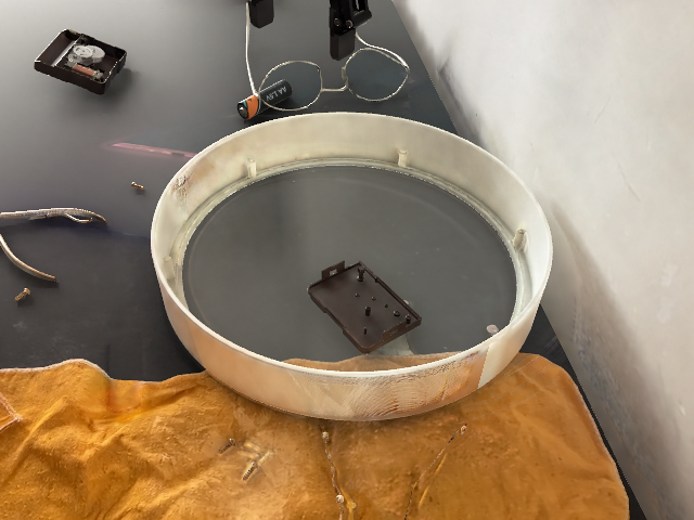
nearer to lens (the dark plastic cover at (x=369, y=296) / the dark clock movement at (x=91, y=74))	the dark plastic cover
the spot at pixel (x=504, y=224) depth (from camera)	426 millimeters
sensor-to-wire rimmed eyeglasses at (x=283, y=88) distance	504 millimeters
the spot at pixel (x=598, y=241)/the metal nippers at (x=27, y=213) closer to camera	the spot at pixel (x=598, y=241)
